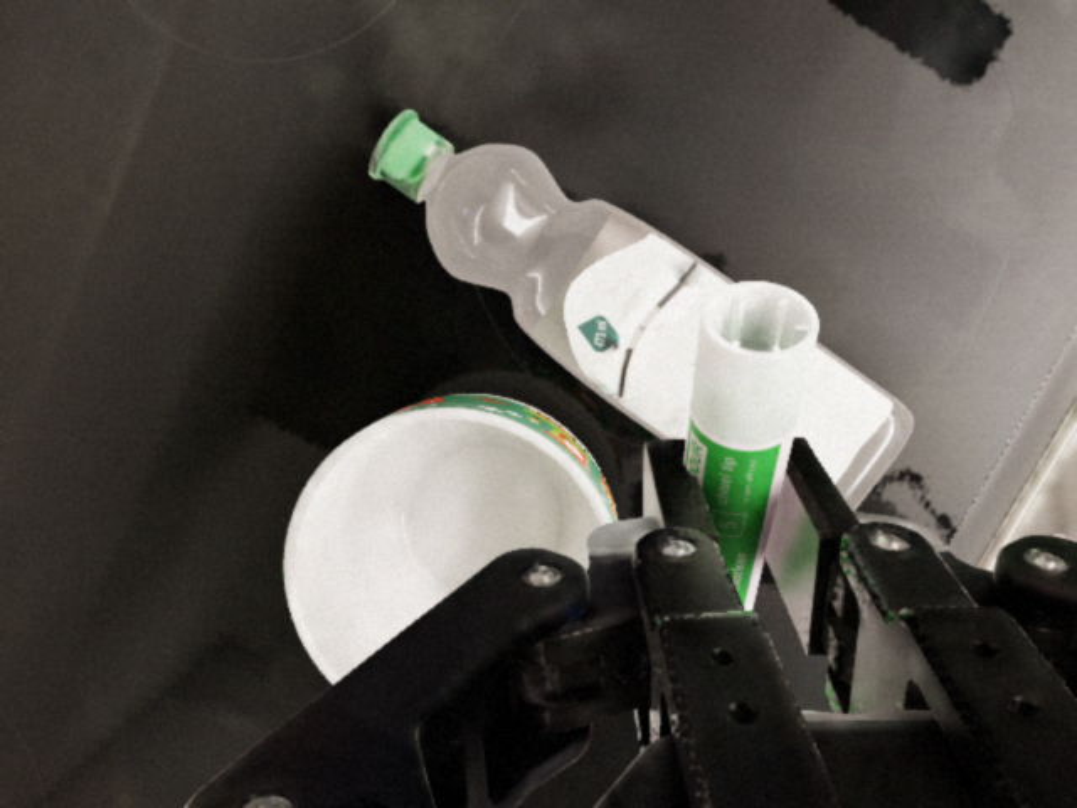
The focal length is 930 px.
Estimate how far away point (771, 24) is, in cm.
37.6
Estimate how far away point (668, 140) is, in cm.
38.6
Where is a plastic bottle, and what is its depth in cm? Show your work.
Pixel: (633, 315)
Opposite edges: (533, 340), (623, 210)
Span in the image = sqrt((623 - 533)^2 + (340 - 210)^2) = 158 px
Actual span ≈ 5.9 cm
Distance from the camera = focal length * actual span / span in the image = 930 * 5.9 / 158 = 34.7 cm
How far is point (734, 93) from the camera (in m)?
0.381
